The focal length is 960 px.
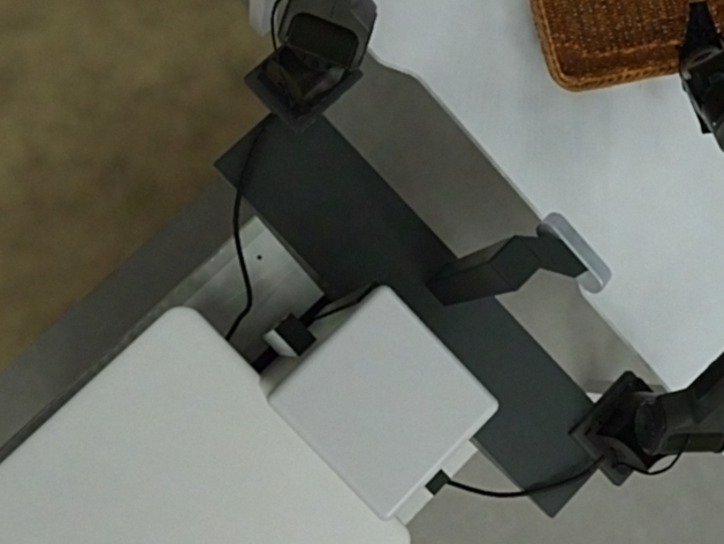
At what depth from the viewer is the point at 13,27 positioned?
76.50 inches

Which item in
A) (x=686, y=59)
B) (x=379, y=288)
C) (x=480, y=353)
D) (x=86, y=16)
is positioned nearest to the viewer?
(x=379, y=288)

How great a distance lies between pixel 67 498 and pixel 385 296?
1.902 feet

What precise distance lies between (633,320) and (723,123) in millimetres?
386

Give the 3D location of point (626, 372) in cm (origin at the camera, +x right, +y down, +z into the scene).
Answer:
(34.6, 13.2, 123.3)

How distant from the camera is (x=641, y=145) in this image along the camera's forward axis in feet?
4.27

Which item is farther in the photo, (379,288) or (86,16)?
(86,16)

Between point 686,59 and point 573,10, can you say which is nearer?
point 686,59

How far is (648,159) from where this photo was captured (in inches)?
51.23

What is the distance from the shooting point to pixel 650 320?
1.28 m

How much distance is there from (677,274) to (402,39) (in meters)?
0.49

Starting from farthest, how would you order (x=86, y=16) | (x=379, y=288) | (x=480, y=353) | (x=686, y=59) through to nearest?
(x=86, y=16) > (x=480, y=353) > (x=686, y=59) > (x=379, y=288)

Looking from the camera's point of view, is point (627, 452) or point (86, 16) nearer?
point (627, 452)

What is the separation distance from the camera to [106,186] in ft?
6.37

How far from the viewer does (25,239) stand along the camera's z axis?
1914 mm

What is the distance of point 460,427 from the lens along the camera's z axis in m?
0.83

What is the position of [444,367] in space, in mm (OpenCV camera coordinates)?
(73, 83, 837)

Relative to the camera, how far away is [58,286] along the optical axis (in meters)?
1.91

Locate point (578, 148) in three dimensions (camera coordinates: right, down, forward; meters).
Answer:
(0.296, -0.169, 1.290)

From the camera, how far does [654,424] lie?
1057mm

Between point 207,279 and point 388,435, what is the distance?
62.8 cm

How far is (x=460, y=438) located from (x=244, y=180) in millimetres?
494

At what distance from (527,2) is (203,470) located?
0.76m
